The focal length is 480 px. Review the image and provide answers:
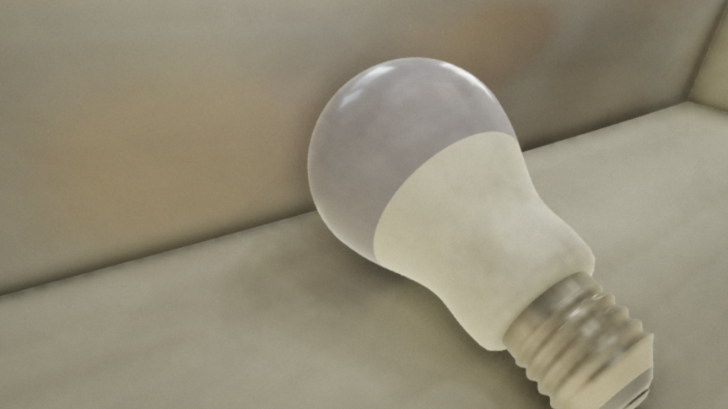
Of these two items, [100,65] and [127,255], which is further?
[127,255]

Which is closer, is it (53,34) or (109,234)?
(53,34)

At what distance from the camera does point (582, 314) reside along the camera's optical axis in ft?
0.305

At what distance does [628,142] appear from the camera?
0.259m

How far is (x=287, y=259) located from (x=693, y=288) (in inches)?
5.05

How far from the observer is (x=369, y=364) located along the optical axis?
113 mm

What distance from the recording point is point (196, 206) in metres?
0.146

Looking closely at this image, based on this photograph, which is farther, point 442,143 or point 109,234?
point 109,234

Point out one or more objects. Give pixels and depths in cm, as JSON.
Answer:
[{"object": "light bulb", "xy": [442, 210], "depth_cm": 10.8}]

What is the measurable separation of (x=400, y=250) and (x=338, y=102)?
4.1 centimetres

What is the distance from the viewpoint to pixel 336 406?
0.102 meters

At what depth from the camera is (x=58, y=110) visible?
113 millimetres

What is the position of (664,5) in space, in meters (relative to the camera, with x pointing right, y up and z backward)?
(0.166, 0.110, -0.260)

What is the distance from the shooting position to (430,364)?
114mm

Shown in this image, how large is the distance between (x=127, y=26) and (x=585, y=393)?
125mm

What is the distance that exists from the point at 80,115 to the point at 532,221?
4.19 inches

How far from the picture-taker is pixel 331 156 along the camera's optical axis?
119mm

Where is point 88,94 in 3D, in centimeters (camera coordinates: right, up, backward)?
(-6.4, 2.5, -11.5)
